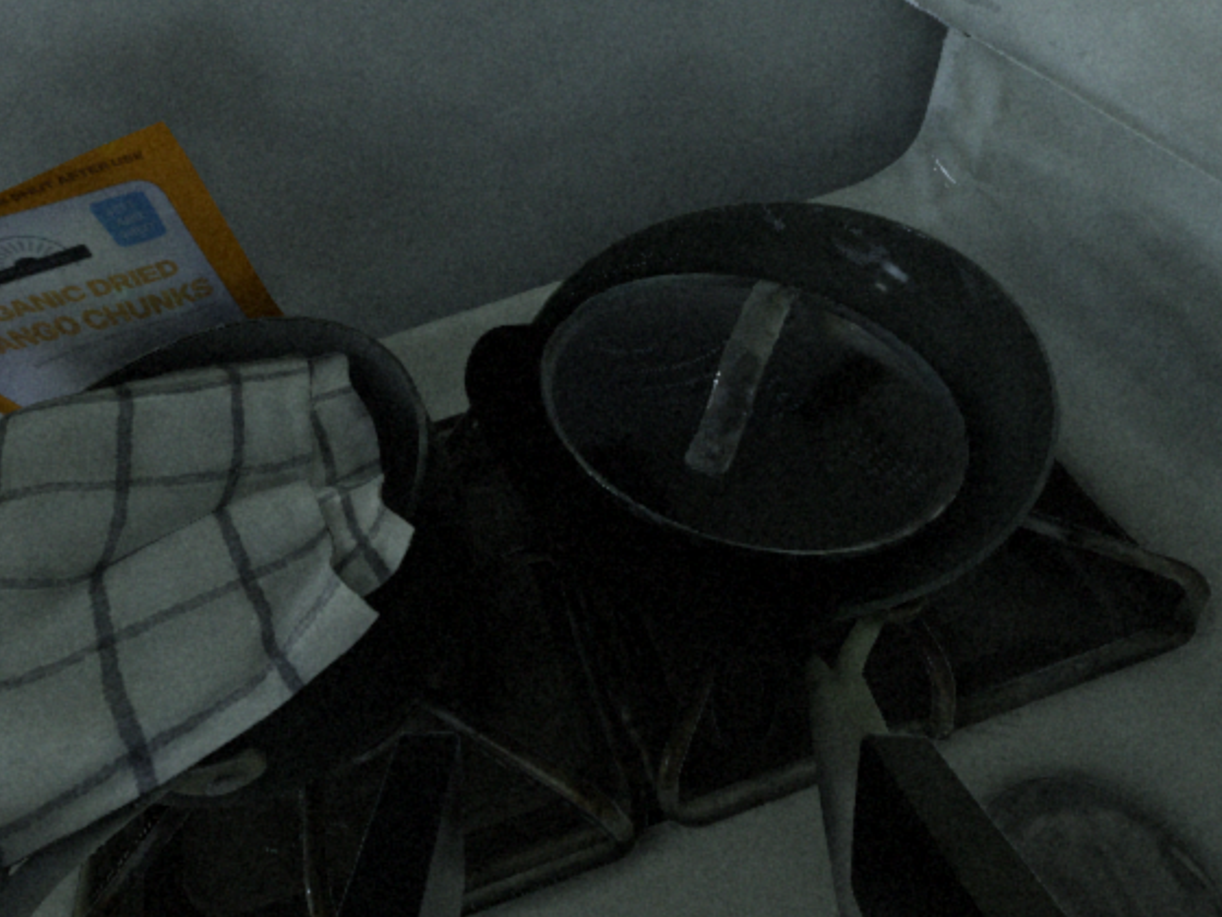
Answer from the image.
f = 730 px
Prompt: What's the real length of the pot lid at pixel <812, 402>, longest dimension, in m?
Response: 0.166 metres

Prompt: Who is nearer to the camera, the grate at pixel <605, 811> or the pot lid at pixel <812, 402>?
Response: the grate

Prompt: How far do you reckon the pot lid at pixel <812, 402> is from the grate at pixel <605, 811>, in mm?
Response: 161 millimetres

